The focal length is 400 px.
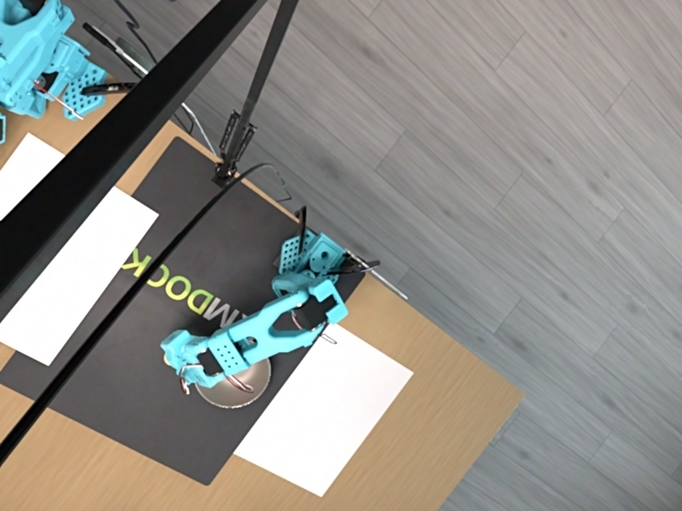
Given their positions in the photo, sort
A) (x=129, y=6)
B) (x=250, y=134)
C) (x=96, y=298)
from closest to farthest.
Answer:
(x=250, y=134) → (x=96, y=298) → (x=129, y=6)

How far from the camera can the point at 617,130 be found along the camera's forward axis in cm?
161.6

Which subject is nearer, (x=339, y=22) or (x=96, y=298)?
(x=96, y=298)

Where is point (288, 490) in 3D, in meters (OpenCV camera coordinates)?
(-0.098, 0.442, 0.753)

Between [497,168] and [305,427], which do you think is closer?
[305,427]

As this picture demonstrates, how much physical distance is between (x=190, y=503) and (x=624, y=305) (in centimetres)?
184.2

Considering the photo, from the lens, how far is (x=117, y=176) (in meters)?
0.106

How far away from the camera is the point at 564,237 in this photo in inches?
64.58

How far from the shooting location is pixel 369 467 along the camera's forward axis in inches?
30.70

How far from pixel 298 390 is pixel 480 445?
0.404 m

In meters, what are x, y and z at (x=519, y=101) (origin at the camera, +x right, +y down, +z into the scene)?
(0.675, -0.584, 1.516)

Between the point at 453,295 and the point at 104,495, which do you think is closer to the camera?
the point at 104,495

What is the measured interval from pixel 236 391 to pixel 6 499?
40.6 cm

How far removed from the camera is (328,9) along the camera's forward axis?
4.383 feet

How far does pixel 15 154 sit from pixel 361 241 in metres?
1.052

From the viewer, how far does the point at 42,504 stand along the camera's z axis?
669 millimetres

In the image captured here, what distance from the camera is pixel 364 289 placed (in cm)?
72.4

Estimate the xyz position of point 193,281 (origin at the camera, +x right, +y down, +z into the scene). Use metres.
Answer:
(-0.244, 0.044, 0.662)

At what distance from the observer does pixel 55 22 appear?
469 millimetres

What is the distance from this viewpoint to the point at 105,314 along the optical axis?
643mm

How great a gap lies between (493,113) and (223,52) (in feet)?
5.111

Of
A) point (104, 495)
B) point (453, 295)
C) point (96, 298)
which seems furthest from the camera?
point (453, 295)

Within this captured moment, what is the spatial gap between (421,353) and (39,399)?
2.365ft
